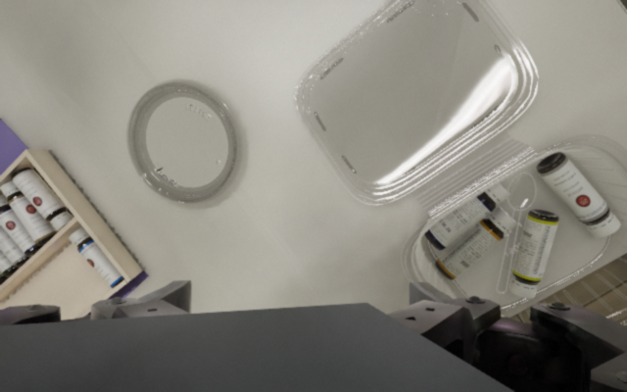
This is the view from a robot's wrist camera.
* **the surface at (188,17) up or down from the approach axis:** up
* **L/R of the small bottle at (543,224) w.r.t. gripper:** right
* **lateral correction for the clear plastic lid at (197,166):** left
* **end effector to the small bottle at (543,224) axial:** 15.7 cm
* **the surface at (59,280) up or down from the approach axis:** down
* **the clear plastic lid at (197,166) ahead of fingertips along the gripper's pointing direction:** 23.2 cm
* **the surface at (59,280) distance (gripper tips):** 44.8 cm
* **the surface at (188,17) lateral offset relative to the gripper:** left 11.6 cm
